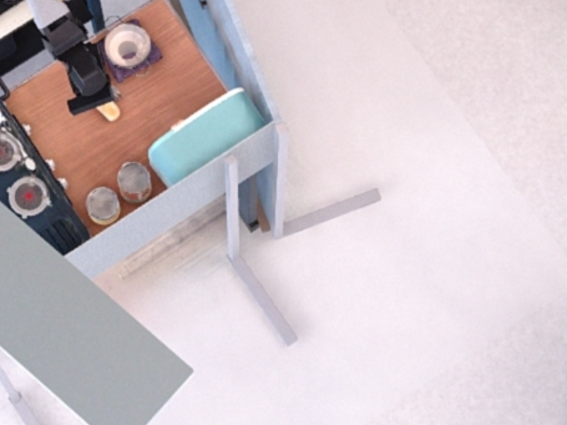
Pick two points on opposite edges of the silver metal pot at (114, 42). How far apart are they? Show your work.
Actual size ≈ 9.8 cm
Edges: (103, 46), (150, 46)
Size in the image = 150 − 103 = 47 px
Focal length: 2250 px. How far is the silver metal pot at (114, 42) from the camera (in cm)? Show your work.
Distance = focal length × actual size / size in the image = 2250 × 9.8 / 47 = 469.1 cm
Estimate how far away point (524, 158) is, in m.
5.362
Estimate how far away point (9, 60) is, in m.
5.273
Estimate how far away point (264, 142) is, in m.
4.548
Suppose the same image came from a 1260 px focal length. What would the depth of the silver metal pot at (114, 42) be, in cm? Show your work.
Distance = focal length × actual size / size in the image = 1260 × 9.8 / 47 = 262.7 cm
